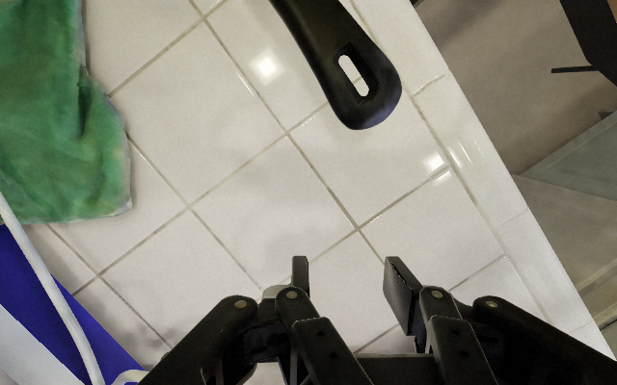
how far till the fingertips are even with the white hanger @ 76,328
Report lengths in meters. Roughly 0.062 m ahead of the tips.
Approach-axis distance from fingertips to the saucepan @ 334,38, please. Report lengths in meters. 0.013 m along the approach axis.
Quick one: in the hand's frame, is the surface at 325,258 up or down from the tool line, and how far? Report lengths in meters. The TCP, moving up or down in the gripper's frame to center on the surface at 325,258, needs to go 0.052 m down.
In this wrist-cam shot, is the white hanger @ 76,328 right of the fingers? No.
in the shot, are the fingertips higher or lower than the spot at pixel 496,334 In the shot, the fingertips appear higher than the spot at pixel 496,334.
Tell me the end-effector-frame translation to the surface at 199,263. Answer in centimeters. In gripper coordinates, the offset from the fingertips to the surface at 199,263 is 11.5 cm to the left, 5.4 cm down and 13.4 cm forward.
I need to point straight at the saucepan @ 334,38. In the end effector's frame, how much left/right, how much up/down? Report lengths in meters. It's 0.006 m to the left and 0.117 m up.
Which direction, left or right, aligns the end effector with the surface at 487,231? Right, judging by the image.
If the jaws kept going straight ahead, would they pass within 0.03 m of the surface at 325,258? No.
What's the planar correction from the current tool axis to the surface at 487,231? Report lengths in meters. To line the gripper up with the surface at 487,231 in its own frame, it should move 0.163 m to the right and 0.027 m down.
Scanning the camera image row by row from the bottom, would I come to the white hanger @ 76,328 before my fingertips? Yes.
